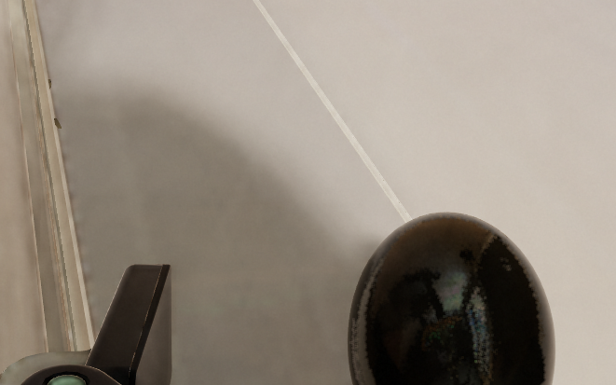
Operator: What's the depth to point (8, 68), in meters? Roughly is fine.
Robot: 0.35 m
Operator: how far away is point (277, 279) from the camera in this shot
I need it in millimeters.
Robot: 258 mm
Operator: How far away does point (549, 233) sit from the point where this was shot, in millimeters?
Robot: 307 mm
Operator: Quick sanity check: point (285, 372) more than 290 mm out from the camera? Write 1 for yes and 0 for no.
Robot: 0
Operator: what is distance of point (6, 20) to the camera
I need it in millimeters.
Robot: 387 mm
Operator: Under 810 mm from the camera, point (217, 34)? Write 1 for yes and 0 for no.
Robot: 1
